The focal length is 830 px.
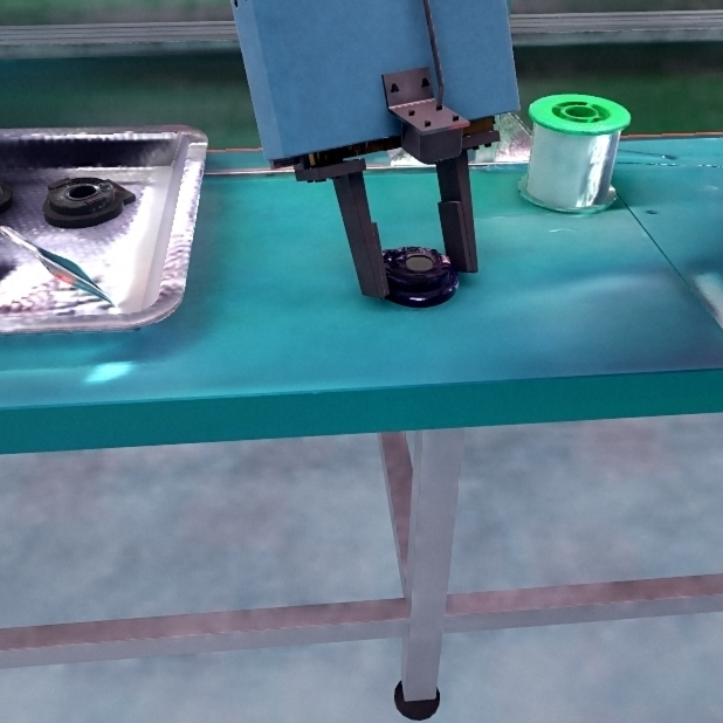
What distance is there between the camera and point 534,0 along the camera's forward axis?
0.99 m

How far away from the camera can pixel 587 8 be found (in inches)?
37.85

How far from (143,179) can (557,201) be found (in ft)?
0.93

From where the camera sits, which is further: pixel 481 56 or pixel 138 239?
pixel 138 239

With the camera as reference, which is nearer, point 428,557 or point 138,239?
point 138,239

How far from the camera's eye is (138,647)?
93.8 centimetres

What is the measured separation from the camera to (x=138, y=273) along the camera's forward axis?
1.605ft

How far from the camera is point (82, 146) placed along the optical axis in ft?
1.94

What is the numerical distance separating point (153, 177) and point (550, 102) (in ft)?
0.91

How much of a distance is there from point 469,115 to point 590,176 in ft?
0.43

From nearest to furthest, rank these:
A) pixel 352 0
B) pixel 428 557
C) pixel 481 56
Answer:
1. pixel 352 0
2. pixel 481 56
3. pixel 428 557

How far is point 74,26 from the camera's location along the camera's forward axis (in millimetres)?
853

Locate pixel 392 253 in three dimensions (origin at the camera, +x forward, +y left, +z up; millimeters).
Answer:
(490, -18, 63)

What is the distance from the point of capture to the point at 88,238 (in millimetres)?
519

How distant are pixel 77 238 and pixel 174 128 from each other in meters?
0.13

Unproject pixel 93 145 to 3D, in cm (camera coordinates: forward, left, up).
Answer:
(59.2, 19.0, 15.3)

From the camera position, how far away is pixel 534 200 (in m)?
0.56
